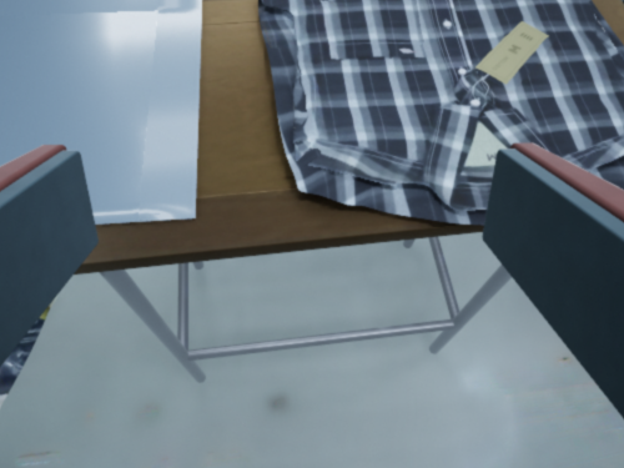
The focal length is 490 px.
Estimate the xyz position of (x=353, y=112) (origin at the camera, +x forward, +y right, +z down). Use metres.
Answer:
(0.515, 0.044, -0.128)

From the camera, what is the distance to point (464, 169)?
0.49 m

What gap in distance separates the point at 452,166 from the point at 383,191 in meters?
0.07

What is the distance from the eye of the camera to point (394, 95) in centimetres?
53.2

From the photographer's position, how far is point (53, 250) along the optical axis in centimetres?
8.0

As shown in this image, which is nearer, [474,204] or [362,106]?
[474,204]

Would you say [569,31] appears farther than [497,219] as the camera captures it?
Yes

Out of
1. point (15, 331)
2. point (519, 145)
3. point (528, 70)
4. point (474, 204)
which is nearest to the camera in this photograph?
point (15, 331)

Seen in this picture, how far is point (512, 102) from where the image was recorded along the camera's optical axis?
53.3cm

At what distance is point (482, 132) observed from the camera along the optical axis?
0.51 m

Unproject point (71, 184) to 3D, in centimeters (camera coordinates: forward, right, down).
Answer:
(8.7, -4.3, -0.9)

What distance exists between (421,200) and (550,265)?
411 millimetres

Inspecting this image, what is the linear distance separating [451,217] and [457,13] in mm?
293

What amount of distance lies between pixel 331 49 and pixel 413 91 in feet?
0.35

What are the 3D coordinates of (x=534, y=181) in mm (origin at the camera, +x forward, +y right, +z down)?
(79, 36, -8)

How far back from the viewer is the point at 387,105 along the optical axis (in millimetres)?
524

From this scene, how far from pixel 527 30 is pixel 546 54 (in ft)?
0.13

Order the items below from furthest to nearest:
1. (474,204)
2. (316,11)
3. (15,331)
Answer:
(316,11) → (474,204) → (15,331)

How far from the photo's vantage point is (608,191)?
7.0 centimetres

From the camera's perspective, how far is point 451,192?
47.0 centimetres

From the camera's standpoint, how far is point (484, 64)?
558 mm

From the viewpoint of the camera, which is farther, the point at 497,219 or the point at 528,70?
the point at 528,70
